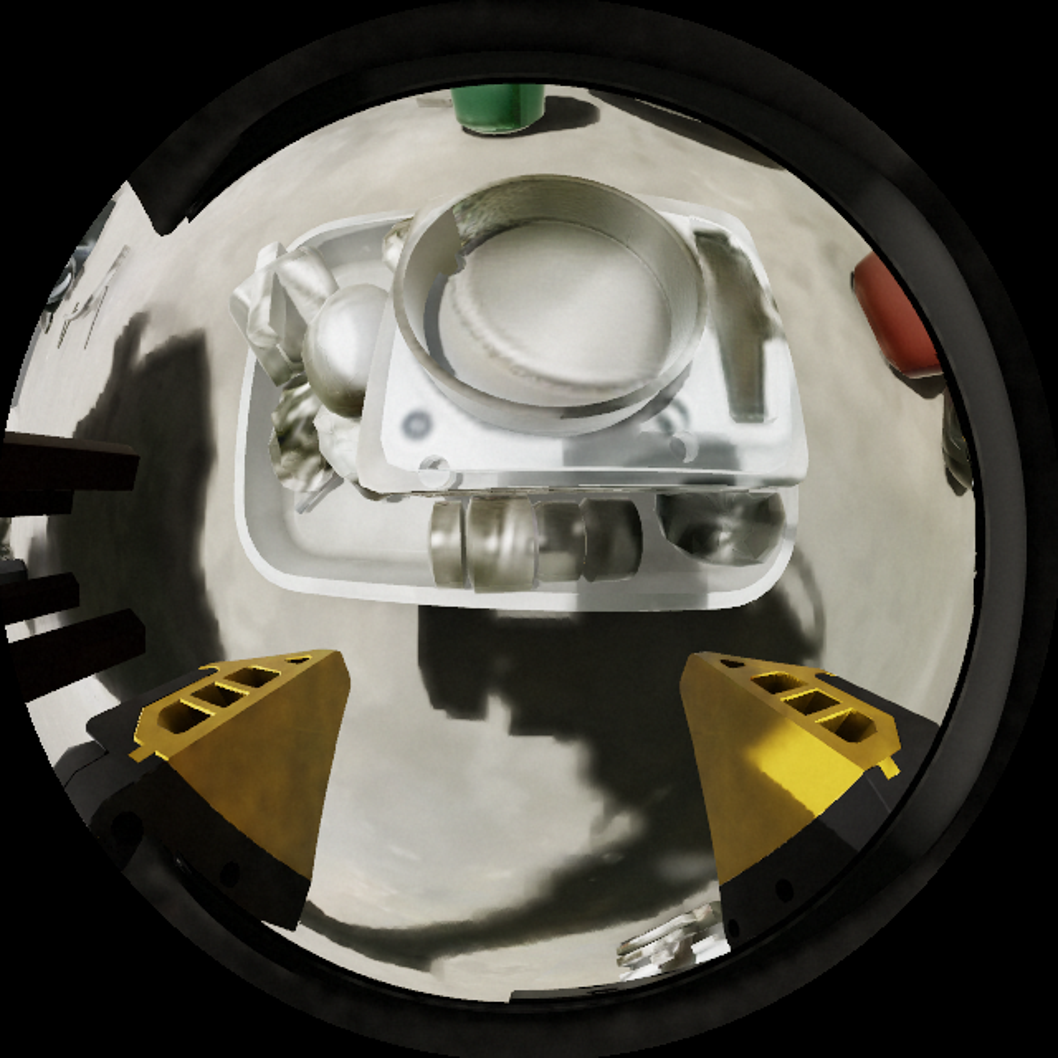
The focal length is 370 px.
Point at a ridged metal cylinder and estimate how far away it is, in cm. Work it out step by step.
Position in the image: (569, 546)
Edges: (426, 546), (642, 538)
Apparent size = sqrt((642 - 426)**2 + (546 - 538)**2) = 216 px
Real size ~ 7.6 cm
Distance = focal length * real size / apparent size = 370 * 7.6 / 216 = 13.0 cm
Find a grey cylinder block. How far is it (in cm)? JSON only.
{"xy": [543, 349], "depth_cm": 8.5}
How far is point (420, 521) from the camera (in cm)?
16.6
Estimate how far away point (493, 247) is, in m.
0.083
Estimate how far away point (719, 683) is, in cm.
7.3
